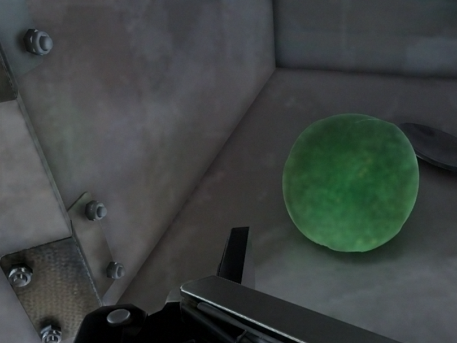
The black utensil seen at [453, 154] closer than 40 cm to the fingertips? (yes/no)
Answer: Yes.
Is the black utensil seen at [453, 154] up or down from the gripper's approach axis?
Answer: Down.
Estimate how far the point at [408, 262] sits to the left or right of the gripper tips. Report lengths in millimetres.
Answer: 26 mm to the right.
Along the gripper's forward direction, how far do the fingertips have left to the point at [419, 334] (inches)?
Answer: 0.4 in.
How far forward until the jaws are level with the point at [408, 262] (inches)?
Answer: 2.0 in.
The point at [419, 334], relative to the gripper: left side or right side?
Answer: Right.
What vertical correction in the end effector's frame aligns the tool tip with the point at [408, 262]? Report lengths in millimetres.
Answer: 41 mm down.
